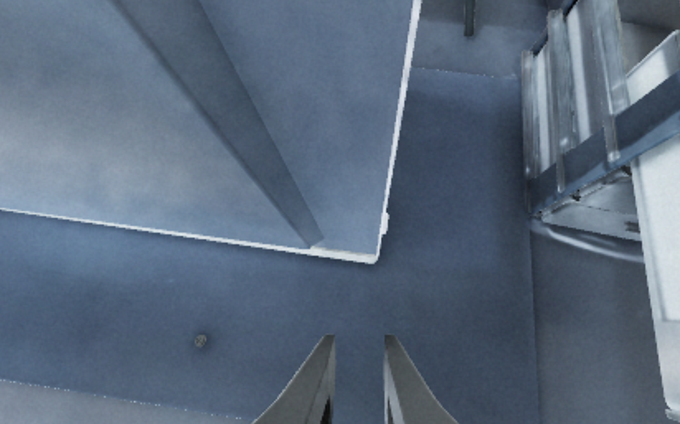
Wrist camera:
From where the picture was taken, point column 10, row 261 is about 277 mm away.
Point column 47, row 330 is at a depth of 261 mm.
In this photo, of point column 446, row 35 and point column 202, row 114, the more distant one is point column 446, row 35.
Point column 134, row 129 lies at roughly 78 mm from the camera.
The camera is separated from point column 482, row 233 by 255 mm.
